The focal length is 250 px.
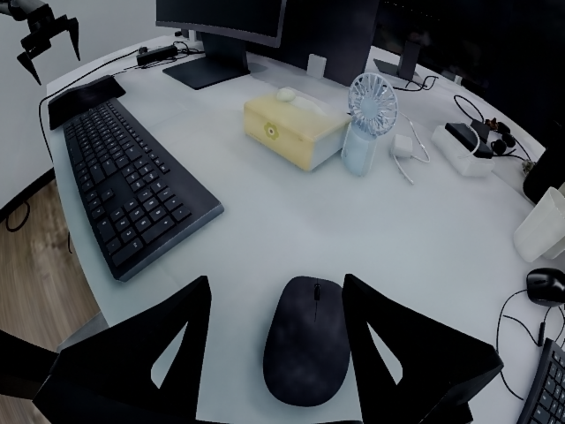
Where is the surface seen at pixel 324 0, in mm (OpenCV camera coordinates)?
(90, -452, 401)

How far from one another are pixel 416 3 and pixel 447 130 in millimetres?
424

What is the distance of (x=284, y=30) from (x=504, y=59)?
578 millimetres

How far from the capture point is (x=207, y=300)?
106mm

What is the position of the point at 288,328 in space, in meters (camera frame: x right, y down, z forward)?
(0.004, 0.085, 0.170)

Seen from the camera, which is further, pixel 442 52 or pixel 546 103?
pixel 442 52

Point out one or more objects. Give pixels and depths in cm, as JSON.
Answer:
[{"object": "yellow tissue box", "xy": [295, 129], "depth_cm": 29.4}, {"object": "grey computer mouse", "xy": [305, 340], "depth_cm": 16.2}, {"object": "black keyboard", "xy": [108, 158], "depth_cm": 29.8}, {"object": "black computer mouse", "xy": [542, 286], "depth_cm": 19.9}, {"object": "small blue fan", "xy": [353, 156], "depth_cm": 30.9}]

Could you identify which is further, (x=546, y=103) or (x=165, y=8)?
(x=165, y=8)

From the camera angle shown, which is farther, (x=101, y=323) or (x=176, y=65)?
(x=101, y=323)

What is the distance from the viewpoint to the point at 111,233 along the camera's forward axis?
0.23 metres

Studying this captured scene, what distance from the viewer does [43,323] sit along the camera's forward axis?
737 mm

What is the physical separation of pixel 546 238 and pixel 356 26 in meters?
0.50

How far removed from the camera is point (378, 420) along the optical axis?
0.202ft

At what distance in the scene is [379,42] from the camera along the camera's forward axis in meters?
0.58

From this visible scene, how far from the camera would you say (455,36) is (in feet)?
1.54

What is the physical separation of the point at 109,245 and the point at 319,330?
0.714 feet

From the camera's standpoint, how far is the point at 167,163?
0.29 m

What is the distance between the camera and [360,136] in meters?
0.28
